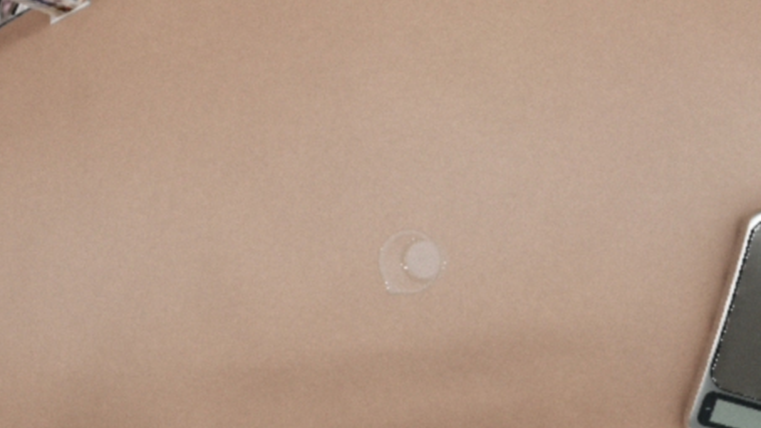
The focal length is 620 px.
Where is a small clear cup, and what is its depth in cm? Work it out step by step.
Location: (399, 272)
Edge pixels: (413, 228), (413, 294)
Size in the image = 294 - 228 = 66 px
Physical size ≈ 5.0 cm
Distance = focal length * physical size / size in the image = 620 * 5.0 / 66 = 47.0 cm
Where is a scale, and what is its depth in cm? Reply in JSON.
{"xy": [760, 371], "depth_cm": 47.7}
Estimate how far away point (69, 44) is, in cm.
55.0
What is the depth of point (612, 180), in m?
0.503
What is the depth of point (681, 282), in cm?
50.4
